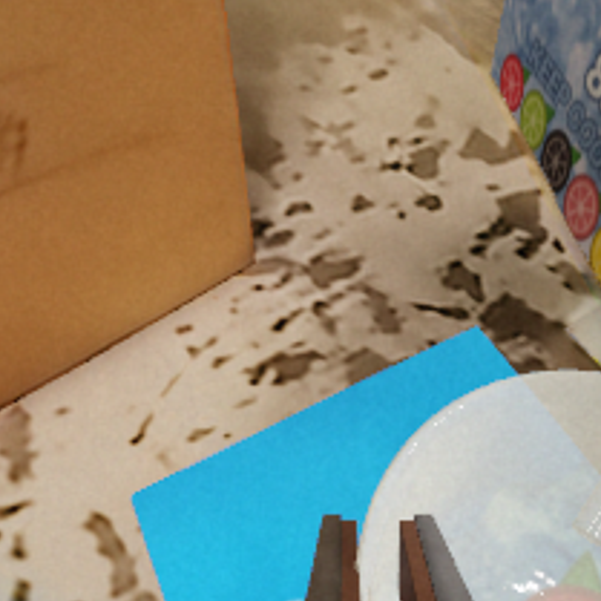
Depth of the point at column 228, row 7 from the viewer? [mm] The point at column 228, row 7 sits about 770 mm away.
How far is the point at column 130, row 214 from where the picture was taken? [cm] Looks like 42.5 cm.
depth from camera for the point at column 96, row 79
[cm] I'd estimate 35.2 cm.
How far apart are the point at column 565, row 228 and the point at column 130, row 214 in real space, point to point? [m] Around 0.342 m, point to point.
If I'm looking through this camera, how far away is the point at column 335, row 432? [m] 0.251 m from the camera.
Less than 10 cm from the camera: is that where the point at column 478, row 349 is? no
